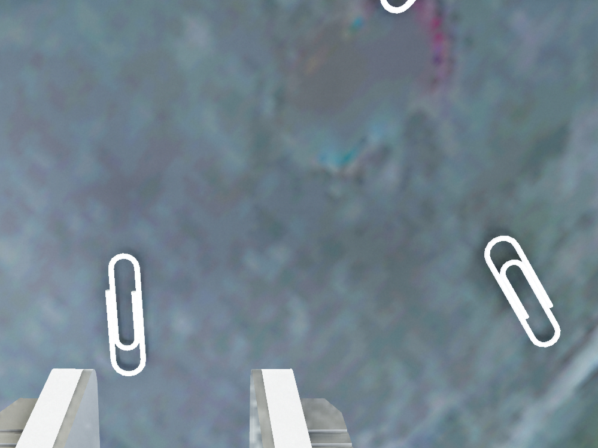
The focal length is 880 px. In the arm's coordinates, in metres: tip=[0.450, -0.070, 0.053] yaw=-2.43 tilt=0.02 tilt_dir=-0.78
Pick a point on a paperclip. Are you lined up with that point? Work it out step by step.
Paperclip: pixel (136, 302)
Where the gripper would land: (183, 325)
Gap right in the image ~ -0.010 m
Gap up in the image ~ 0.006 m
Image right, in the arm's axes = (cos(yaw), sin(yaw)) = (cos(-2.43), sin(-2.43)) = (-0.757, -0.653)
Image up, in the arm's axes = (-sin(yaw), cos(yaw)) = (0.653, -0.757)
Move = gap right * image right + gap up * image up = -0.010 * (-0.757, -0.653) + 0.006 * (0.653, -0.757) = (0.011, 0.002) m
New position = tip + move = (0.450, -0.070) + (0.011, 0.002) = (0.461, -0.068) m
Distance to move = sqrt(0.011**2 + 0.002**2) = 0.011 m
Lined up (within 0.02 m)? 0.011 < 0.02, so yes
